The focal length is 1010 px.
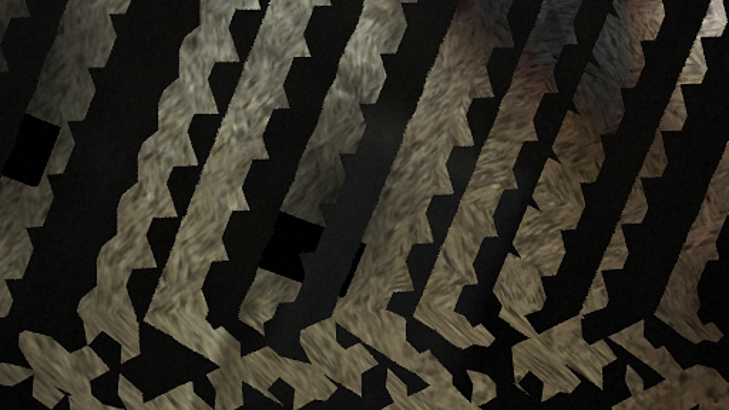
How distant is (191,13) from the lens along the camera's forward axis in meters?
0.659

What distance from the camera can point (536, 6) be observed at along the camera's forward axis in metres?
0.709

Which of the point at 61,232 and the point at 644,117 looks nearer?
the point at 61,232

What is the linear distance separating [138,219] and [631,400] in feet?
1.324

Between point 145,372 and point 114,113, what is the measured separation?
0.577 feet

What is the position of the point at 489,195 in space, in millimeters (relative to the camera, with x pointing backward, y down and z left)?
(-742, -7, -91)

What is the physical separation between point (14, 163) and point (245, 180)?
151 mm

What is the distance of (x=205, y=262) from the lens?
704mm

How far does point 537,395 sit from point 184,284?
0.273 m

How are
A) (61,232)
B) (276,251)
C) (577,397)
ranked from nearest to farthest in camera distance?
(61,232)
(276,251)
(577,397)

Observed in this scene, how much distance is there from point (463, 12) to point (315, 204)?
172mm

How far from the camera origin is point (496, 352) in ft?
2.429

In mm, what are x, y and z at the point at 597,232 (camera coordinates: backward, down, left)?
(-744, 20, -171)

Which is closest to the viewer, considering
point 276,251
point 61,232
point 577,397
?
point 61,232

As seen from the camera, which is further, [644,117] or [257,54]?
[644,117]

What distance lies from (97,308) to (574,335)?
0.354 m

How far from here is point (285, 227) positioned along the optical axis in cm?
71.3

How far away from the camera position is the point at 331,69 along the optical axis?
0.684m

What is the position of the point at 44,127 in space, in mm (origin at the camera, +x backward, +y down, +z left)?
(-668, -51, 211)

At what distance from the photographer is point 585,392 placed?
2.497ft

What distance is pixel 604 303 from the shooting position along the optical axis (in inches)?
30.53

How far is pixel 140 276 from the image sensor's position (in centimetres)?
67.6

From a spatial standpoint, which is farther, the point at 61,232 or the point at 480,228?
the point at 480,228
